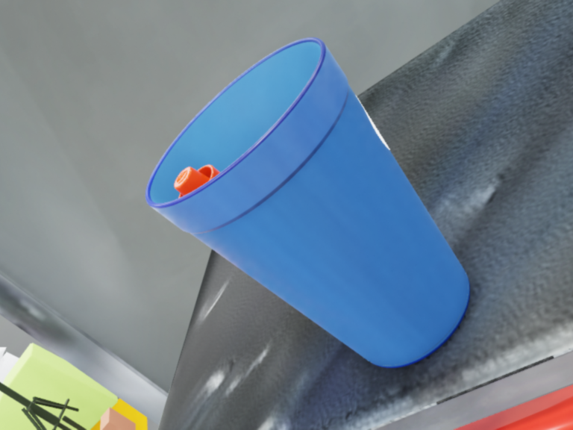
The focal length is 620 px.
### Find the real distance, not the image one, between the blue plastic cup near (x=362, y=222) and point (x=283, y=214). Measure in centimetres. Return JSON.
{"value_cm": 3.0}

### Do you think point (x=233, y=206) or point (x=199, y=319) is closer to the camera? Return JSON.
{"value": "point (x=233, y=206)"}

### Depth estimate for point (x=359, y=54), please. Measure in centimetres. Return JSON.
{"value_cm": 70.6}

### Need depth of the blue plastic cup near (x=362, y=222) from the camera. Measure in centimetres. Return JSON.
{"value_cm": 21.4}

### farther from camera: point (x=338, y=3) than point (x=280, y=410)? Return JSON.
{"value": true}

